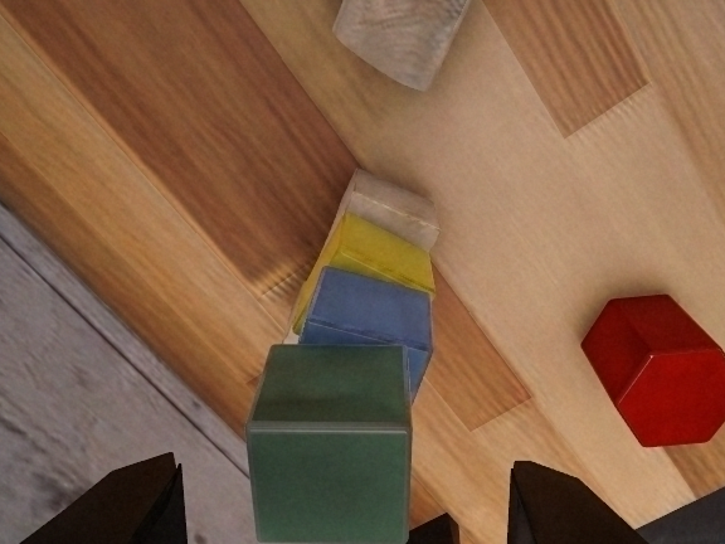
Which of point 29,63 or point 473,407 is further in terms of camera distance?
point 473,407

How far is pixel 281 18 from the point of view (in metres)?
0.19

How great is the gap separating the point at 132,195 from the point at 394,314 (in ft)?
0.38

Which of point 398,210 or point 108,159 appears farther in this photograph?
point 108,159

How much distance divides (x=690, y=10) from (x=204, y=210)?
16.8 cm

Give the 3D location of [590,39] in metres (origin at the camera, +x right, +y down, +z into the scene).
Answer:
(0.071, -0.072, 0.190)

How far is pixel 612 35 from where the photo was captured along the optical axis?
0.622ft

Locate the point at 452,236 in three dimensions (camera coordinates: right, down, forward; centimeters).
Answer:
(3.2, -1.3, 21.7)

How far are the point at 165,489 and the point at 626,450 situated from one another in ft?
0.72

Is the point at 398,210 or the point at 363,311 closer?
the point at 363,311

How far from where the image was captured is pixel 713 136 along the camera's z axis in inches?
7.95

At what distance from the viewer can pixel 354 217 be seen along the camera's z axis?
0.583ft

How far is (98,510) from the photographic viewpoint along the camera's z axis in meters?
0.09

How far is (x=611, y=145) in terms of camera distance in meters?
0.20

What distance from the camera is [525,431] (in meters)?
0.25

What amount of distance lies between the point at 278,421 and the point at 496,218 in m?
0.13

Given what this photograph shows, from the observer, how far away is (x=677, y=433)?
0.663ft
